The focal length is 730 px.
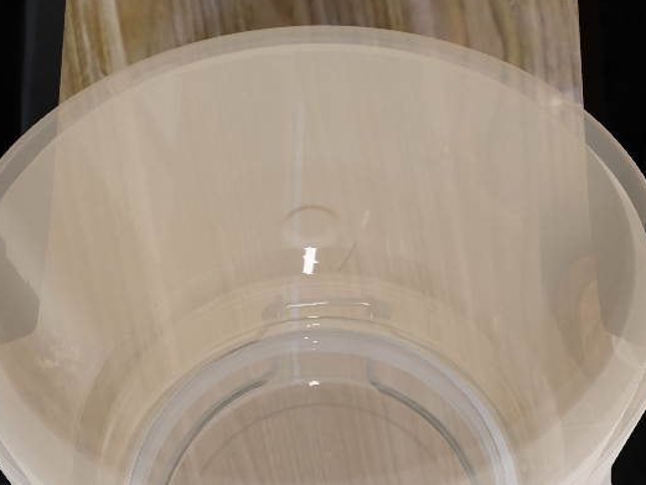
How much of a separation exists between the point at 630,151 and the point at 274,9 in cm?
32.7

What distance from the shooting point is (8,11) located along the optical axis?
10.9 centimetres

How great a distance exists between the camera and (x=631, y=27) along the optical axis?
0.345ft

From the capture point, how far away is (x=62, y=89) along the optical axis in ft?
1.417

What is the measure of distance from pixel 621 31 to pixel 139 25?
0.357 m

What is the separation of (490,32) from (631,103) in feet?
0.948

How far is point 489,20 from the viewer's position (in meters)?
0.373

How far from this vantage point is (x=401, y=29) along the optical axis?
383mm

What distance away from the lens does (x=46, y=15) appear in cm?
11.3

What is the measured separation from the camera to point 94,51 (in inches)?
16.72

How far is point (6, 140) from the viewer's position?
4.03 inches

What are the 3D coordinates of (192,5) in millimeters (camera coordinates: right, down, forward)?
(-72, -131, 408)

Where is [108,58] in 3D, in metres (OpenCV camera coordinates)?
(-0.123, -0.105, 0.423)

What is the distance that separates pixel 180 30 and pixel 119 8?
0.039 meters

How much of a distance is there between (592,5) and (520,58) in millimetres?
273

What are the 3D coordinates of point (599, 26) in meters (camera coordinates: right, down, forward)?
(0.041, -0.032, 0.107)

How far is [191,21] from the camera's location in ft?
1.343
